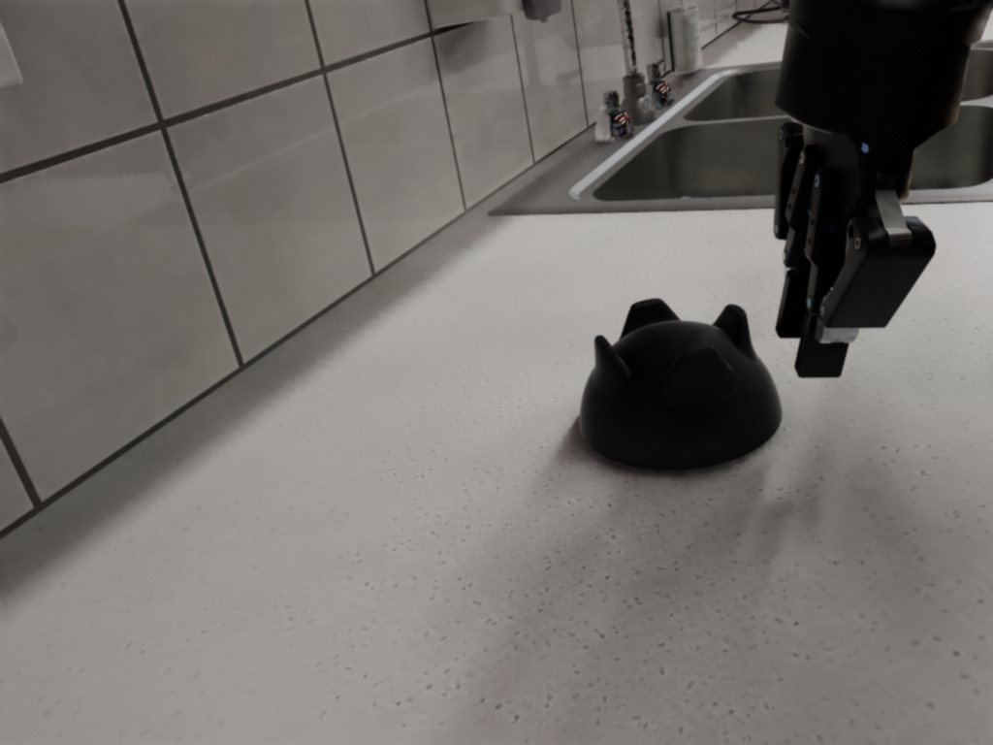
- the black bowl at pixel (653, 401) grip opening (millimeters): 111
- camera depth of the black bowl at pixel (653, 401) (millimeters): 498
